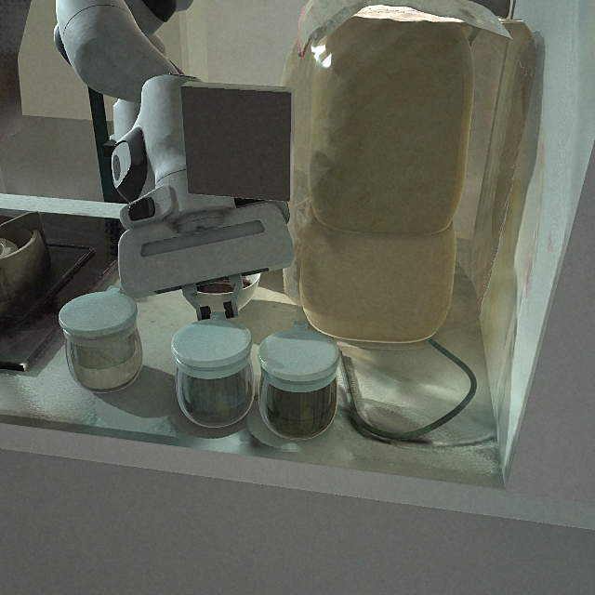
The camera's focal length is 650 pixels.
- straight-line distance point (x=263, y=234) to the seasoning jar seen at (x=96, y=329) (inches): 8.3
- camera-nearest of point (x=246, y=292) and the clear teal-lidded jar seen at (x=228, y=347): clear teal-lidded jar seen at (x=228, y=347)
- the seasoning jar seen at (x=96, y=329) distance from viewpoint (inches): 27.8
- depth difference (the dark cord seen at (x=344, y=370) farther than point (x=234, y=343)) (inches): 4.3
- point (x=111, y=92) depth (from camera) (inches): 36.8
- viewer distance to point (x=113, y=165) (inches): 32.4
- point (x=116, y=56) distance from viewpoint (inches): 35.1
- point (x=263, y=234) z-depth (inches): 29.1
